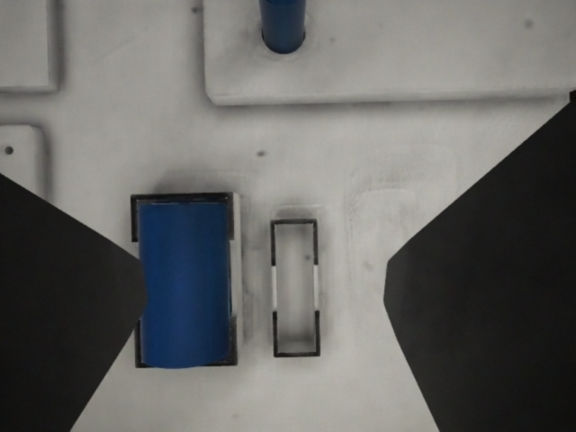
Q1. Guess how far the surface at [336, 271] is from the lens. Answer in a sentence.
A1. The distance between the camera and the surface at [336, 271] comes out to 17.5 cm.

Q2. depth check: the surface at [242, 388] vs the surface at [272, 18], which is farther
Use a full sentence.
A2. Comparing the surface at [242, 388] with the surface at [272, 18], the object at greater depth is the surface at [242, 388].

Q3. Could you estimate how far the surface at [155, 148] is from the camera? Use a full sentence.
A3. The estimated depth of the surface at [155, 148] from the camera is 17.4 cm.

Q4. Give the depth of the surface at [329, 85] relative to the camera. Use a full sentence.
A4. The surface at [329, 85] has a depth from the camera of 16.0 cm.

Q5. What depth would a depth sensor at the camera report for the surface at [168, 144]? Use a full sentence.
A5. The range from the camera to the surface at [168, 144] is 17.4 cm.

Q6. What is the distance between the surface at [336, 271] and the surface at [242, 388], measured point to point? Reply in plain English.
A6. Straight-line distance, the surface at [336, 271] to the surface at [242, 388]: 6.4 cm.

